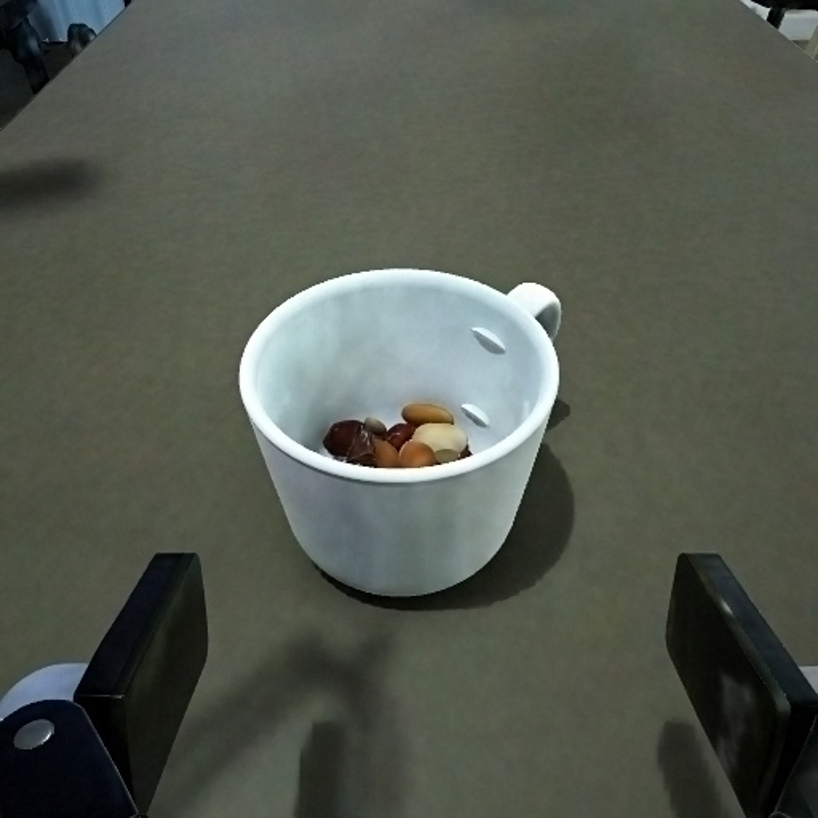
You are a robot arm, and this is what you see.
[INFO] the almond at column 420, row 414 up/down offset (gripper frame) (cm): down: 1.7
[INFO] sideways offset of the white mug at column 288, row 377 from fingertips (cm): left: 4.4
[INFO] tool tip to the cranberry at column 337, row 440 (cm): 11.2
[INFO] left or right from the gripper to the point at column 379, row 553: left
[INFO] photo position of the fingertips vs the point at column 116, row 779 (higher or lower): higher
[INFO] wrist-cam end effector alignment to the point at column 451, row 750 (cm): right: 0.7; down: 7.9
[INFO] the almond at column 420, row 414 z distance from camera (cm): 25.3
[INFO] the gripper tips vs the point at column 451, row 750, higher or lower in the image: higher
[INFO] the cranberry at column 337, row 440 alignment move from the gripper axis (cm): left: 3.0; down: 2.4
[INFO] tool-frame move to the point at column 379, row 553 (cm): left: 1.3; down: 3.0; forward: 4.3
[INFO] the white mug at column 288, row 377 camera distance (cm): 22.4
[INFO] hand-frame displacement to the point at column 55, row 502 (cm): left: 13.5; down: 4.7; forward: 10.1
